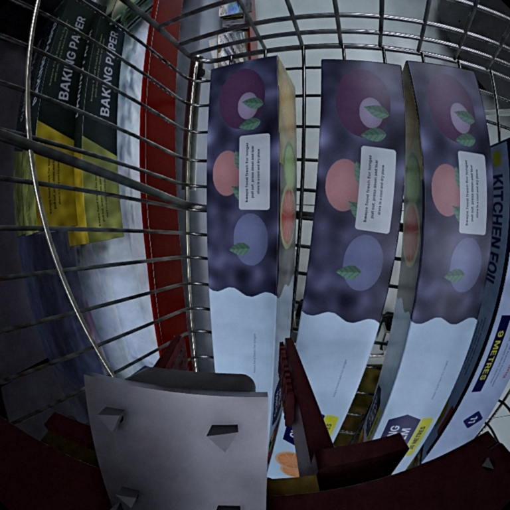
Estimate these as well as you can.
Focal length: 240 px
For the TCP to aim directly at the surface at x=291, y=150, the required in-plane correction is 34 millimeters right and 112 millimeters up.
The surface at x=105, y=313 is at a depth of 302 millimeters.
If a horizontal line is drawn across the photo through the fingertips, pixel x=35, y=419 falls below it.
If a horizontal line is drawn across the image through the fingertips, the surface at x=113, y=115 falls above it.
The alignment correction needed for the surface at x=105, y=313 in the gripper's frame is 206 millimeters left and 66 millimeters down.
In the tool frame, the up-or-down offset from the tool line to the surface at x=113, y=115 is 195 millimeters up.
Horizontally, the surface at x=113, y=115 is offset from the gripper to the left.
